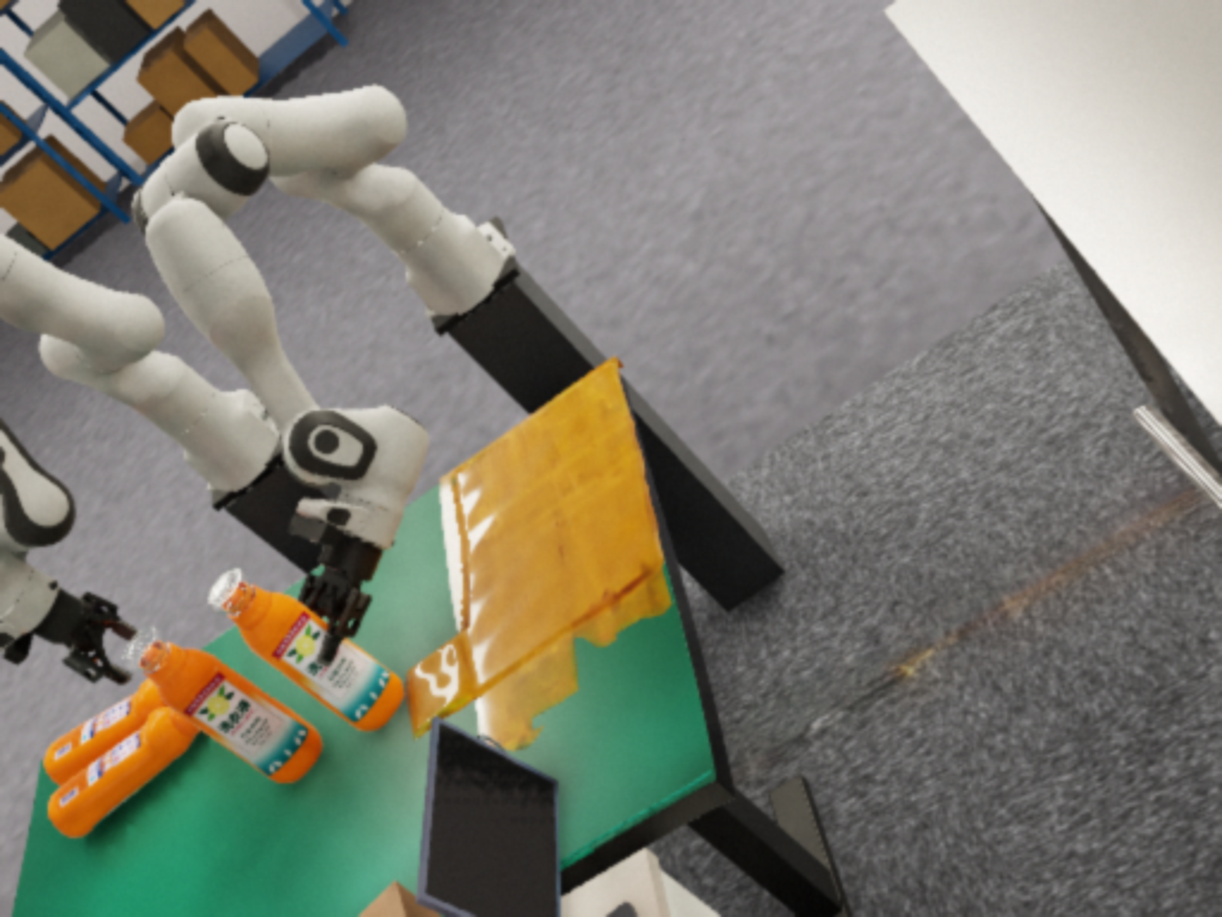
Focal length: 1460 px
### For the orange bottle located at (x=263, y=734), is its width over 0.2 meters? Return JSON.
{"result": false}

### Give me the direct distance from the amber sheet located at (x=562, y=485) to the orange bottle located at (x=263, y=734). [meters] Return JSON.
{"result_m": 0.52}

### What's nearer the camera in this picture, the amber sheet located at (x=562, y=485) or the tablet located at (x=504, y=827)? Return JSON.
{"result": "tablet"}

